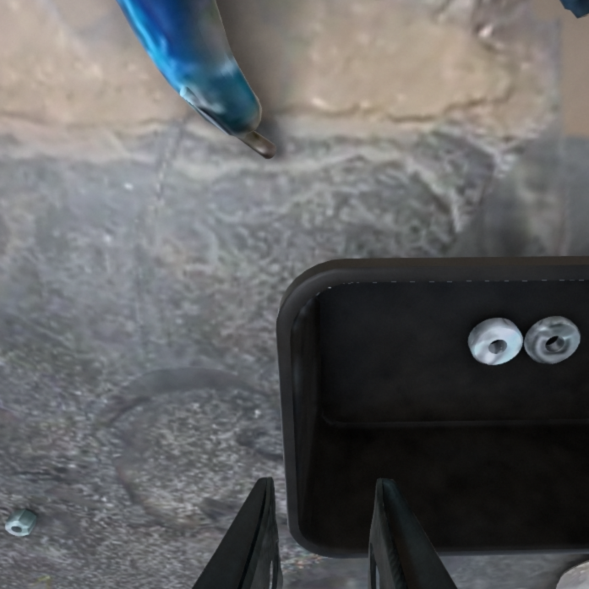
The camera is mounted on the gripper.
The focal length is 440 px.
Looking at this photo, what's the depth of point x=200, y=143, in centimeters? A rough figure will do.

approximately 16 centimeters

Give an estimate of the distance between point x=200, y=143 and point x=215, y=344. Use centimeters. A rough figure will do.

approximately 9 centimeters

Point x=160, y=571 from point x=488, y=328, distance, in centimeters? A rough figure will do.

approximately 26 centimeters

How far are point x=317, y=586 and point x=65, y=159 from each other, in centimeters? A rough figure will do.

approximately 29 centimeters

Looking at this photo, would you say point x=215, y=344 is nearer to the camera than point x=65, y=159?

no

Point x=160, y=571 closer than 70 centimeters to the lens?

yes

